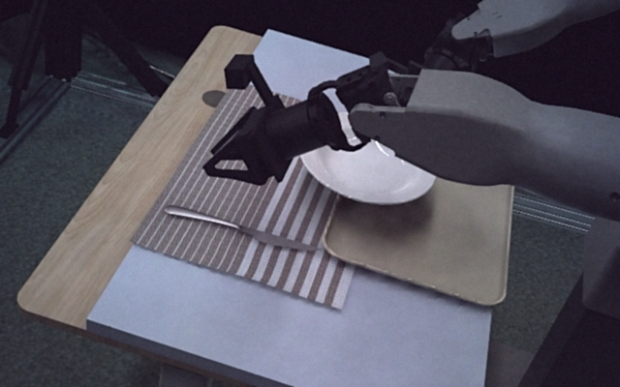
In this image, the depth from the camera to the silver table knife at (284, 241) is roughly 1.18 m.
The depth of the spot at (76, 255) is 1.12 m.
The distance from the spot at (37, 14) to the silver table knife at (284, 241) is 1.40 m.
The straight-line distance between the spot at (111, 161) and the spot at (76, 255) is 1.22 m.
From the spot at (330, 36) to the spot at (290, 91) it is 1.18 m.
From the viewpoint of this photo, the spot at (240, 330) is 1.05 m away.
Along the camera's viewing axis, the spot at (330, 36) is 2.62 m out.
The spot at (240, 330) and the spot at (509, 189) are 0.55 m apart.
